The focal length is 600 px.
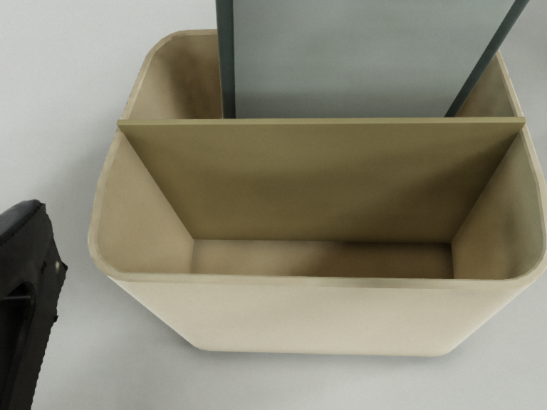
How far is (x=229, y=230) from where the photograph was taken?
258mm

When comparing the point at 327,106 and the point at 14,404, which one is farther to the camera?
the point at 327,106

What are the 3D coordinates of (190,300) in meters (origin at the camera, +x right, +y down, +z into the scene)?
(-0.024, 0.028, 0.173)

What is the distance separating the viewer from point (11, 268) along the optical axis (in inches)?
3.45

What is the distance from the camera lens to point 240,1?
0.512 feet

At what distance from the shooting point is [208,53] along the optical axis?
0.23 m

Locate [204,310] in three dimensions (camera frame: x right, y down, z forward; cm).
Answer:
(-2.1, 3.2, 18.4)

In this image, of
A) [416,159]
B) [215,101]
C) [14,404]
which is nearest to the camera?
[14,404]

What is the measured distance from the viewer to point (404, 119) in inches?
6.76

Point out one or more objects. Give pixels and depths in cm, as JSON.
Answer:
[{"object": "beige pen holder", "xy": [337, 245], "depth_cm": 26.4}]

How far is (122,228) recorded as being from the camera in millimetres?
182

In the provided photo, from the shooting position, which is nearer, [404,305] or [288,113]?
[404,305]

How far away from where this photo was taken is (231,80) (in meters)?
0.19

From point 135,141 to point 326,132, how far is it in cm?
6.0

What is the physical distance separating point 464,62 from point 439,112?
2.8 cm

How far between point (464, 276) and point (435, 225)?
23 mm

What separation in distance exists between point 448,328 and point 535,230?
0.164 feet

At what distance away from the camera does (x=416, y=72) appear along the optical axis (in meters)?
0.18
